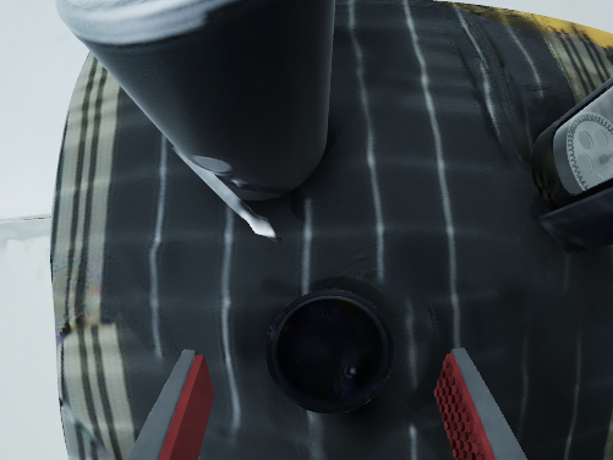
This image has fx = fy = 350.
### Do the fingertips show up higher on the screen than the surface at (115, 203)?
No.

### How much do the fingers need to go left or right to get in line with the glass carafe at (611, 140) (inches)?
About 5.3 inches to the right.

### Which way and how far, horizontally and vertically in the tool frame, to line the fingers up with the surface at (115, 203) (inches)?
Shift 4.9 inches to the left and 1.2 inches up.

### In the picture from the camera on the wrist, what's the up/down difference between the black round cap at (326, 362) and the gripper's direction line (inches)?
That's 1.4 inches down, gripper frame.

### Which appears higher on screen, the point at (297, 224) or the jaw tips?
In the image, the point at (297, 224) appears higher than the jaw tips.

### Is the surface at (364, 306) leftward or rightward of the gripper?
From what I can see, right.

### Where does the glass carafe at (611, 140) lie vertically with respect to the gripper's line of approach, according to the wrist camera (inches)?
Nudge it 3.3 inches up.

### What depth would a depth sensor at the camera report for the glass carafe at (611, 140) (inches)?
4.7 inches, roughly.

